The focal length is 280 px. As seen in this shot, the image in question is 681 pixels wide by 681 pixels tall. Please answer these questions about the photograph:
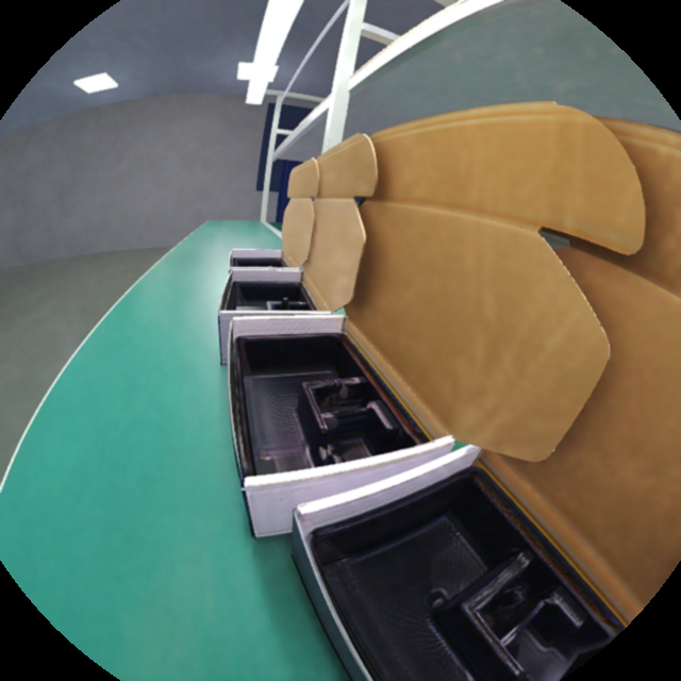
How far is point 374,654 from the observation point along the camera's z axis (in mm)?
69

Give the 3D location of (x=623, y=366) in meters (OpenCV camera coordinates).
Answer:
(0.116, 0.011, 0.072)

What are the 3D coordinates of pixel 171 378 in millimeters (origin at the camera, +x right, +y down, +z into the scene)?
(-165, 37, 237)

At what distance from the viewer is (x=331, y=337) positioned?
276 millimetres

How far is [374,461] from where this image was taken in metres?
0.122

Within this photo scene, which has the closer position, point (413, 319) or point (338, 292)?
point (413, 319)

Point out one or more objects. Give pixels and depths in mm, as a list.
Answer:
- open box [300, 251]: 432 mm

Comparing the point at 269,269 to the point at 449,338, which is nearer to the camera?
the point at 449,338

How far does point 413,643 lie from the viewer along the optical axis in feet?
0.243

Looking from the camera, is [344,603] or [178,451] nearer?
[344,603]

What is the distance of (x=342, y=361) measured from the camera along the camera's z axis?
27.9cm

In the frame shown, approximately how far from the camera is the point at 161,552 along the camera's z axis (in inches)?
3.92

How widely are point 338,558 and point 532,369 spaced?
0.134 metres

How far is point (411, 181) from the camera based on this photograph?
16.6cm

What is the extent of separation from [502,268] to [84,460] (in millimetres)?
291

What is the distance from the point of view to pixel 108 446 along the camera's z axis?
5.86 inches

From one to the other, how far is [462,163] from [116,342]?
1.282ft

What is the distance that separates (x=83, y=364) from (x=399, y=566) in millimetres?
351
